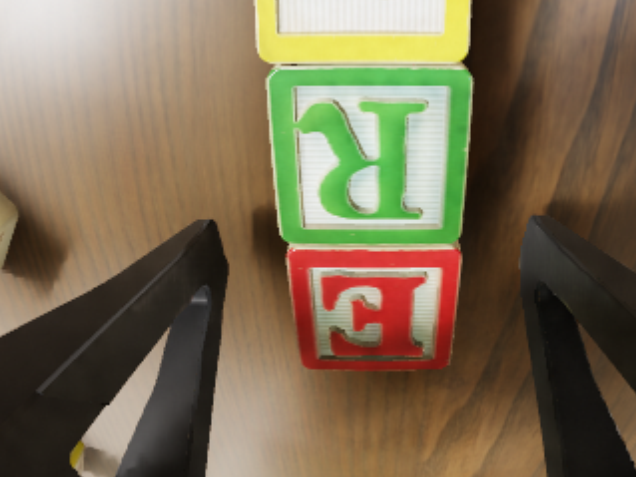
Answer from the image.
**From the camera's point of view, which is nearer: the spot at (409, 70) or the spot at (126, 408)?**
I'd say the spot at (409, 70).

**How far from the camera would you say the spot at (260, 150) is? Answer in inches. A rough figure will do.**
I'd estimate 4 in.

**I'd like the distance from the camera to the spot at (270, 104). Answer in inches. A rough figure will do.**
About 3 in from the camera.

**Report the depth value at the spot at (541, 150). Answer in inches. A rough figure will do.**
The depth is 4 in.

